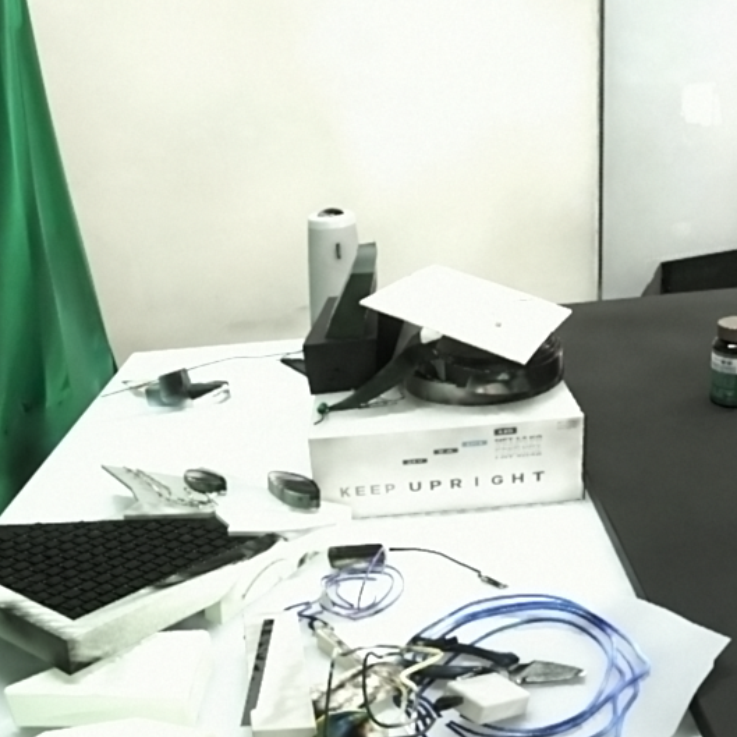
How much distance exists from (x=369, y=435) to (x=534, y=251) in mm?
1560

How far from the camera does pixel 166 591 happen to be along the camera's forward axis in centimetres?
86.8

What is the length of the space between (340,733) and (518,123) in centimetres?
196.9

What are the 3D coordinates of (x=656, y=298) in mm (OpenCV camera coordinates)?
(557, -132, 1759)

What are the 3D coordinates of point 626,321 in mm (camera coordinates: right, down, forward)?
(468, -84, 1651)

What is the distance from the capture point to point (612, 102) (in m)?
2.41

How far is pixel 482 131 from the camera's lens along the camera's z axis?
7.839 ft

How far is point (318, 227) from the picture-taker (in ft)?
5.16

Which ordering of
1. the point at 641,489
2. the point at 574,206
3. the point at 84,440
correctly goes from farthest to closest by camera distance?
1. the point at 574,206
2. the point at 84,440
3. the point at 641,489

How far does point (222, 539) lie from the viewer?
999mm

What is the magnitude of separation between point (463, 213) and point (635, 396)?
1219 mm

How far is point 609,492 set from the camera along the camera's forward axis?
1.06 m

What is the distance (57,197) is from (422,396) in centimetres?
91.8

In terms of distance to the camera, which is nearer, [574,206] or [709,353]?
[709,353]

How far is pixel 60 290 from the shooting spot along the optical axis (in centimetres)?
170.8

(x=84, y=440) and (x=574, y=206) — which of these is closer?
(x=84, y=440)

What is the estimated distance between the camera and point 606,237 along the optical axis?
8.302 feet
